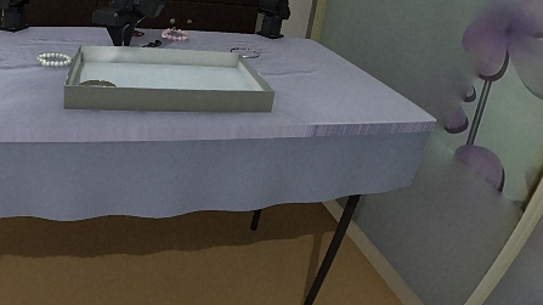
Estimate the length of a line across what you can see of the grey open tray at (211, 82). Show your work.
True size ≈ 36.3 cm
Edge pixels: (67, 76), (268, 83)
Size in the image = sqrt((268 - 67)^2 + (83 - 76)^2) = 201 px
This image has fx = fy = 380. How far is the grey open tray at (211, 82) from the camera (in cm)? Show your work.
Distance from the camera = focal length * true size / size in the image = 380 * 36.3 / 201 = 68.6 cm
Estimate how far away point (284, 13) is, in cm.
109.3
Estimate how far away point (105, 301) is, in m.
1.03
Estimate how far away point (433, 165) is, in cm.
108.5
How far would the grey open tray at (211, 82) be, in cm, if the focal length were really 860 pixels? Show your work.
Distance from the camera = focal length * true size / size in the image = 860 * 36.3 / 201 = 155.3 cm
